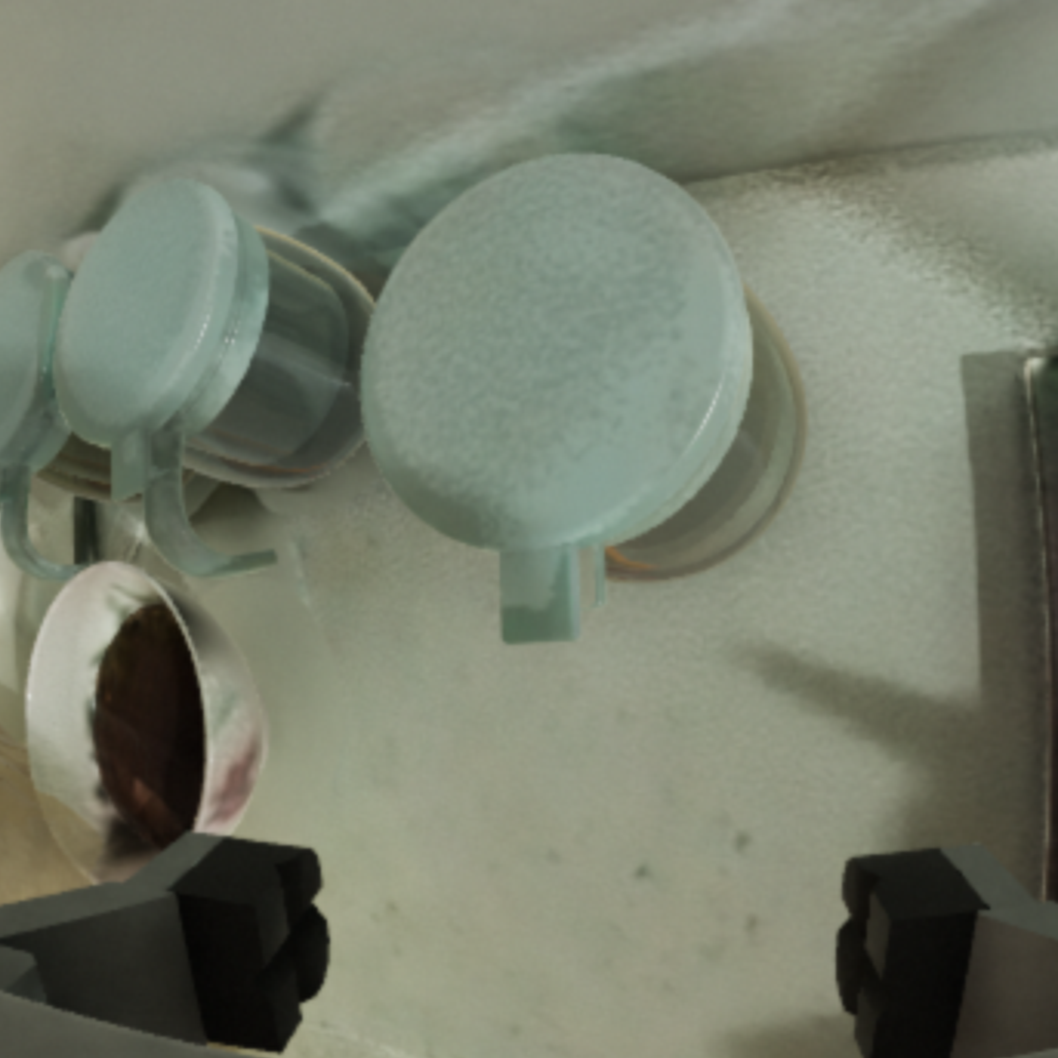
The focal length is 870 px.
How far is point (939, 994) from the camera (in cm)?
6.7
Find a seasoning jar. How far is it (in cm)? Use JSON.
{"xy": [670, 430], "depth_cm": 15.5}
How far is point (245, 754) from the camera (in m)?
0.254
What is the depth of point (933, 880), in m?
0.073
